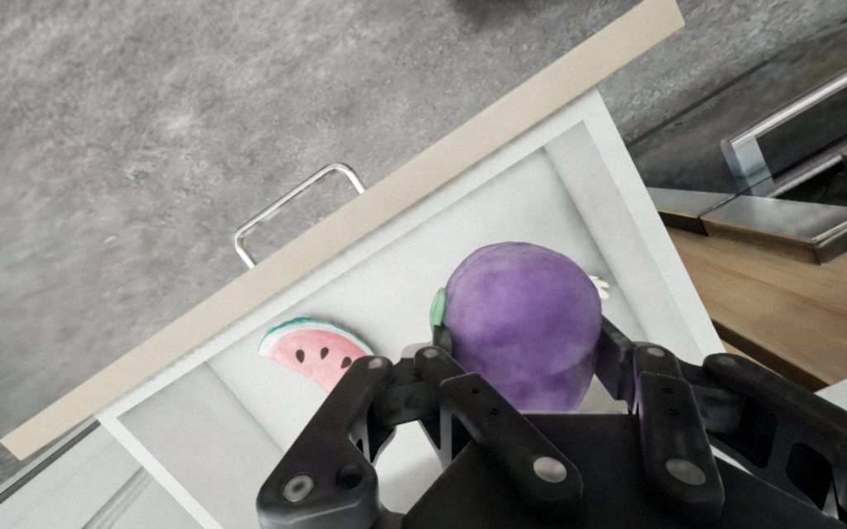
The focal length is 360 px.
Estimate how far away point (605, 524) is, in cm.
6.5
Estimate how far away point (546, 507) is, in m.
0.064
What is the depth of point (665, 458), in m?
0.070
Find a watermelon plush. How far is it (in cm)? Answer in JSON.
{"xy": [308, 344], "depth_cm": 29.0}
